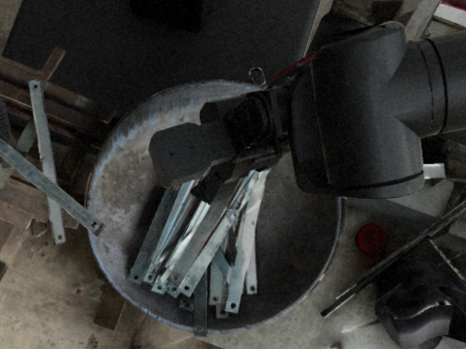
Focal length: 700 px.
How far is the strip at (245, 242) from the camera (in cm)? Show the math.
Actual span ≈ 17.5 cm
Endpoints: (231, 312), (257, 187)
Span in the image = √((257 − 231)² + (312 − 187)²) = 128 px
Depth = focal length × actual span ÷ span in the image = 700 × 17.5 ÷ 128 = 95.7 cm
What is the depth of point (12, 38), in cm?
138.8
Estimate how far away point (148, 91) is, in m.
1.39
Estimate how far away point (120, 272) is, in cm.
91.9
